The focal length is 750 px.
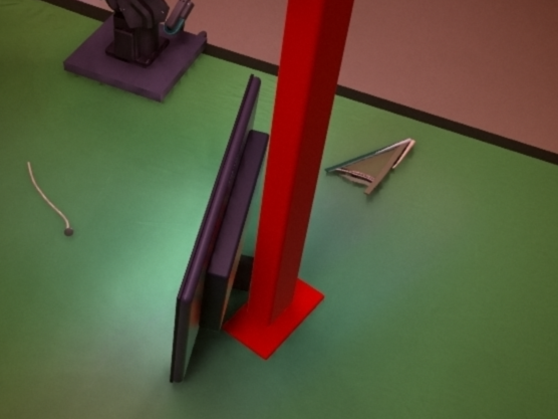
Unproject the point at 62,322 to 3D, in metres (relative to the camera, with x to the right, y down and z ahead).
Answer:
(-0.208, 0.108, 0.714)

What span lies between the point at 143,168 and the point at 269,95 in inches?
8.35

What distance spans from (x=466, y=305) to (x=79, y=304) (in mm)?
393

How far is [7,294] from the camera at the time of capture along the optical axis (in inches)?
28.66

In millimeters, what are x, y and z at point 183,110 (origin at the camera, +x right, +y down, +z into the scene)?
(-121, -126, 947)

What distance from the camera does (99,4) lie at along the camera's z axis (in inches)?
95.33

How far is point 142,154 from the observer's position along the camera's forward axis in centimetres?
88.4

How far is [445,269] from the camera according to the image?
0.81 m

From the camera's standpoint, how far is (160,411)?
0.66 metres

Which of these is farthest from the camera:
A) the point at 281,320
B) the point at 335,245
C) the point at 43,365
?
the point at 335,245

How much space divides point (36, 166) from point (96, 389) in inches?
11.86

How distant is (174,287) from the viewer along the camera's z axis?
75.6cm

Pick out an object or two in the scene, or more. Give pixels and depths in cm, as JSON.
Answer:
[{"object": "flat rectangular panel", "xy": [209, 294], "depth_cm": 63.7}]

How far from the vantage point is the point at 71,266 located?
76.0 cm

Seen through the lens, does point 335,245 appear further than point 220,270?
Yes

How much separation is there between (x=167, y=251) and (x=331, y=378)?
0.719ft

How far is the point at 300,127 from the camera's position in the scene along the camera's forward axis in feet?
1.78

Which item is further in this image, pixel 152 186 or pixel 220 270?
pixel 152 186
